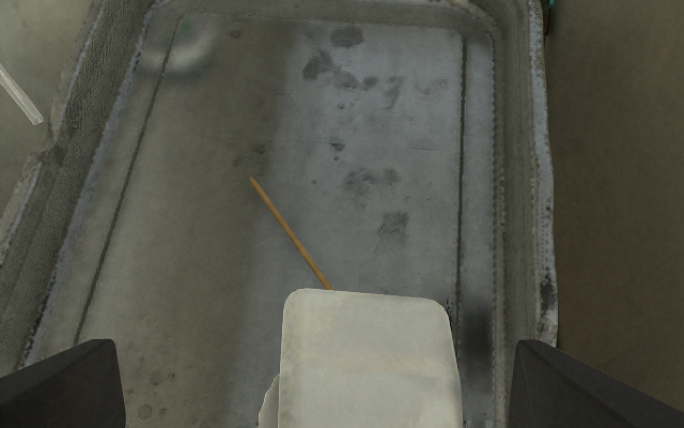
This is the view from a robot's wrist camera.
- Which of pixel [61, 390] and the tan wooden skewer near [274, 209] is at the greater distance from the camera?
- The tan wooden skewer near [274, 209].
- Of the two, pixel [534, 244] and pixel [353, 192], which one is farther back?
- Pixel [353, 192].
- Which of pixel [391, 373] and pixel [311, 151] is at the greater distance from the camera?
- Pixel [311, 151].
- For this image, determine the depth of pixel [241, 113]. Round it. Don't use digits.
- Forty centimetres.
